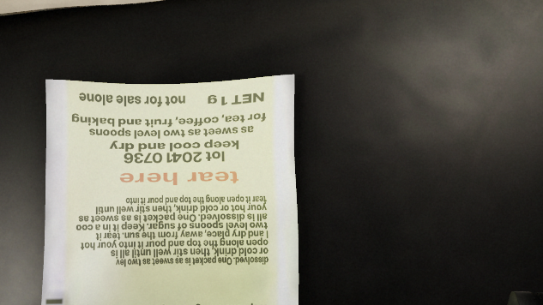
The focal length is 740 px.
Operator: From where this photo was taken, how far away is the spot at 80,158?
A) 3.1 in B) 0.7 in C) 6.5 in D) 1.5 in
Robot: C
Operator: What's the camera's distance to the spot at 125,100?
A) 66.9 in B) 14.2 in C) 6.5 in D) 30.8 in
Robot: C
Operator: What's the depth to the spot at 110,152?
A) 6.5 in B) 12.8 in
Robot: A
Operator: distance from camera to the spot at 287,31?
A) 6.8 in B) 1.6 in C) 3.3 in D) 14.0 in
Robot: A
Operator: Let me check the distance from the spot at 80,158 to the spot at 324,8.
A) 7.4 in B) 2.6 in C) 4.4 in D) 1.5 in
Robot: B
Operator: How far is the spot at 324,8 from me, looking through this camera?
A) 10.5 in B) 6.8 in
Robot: B
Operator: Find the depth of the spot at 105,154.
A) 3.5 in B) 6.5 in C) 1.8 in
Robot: B
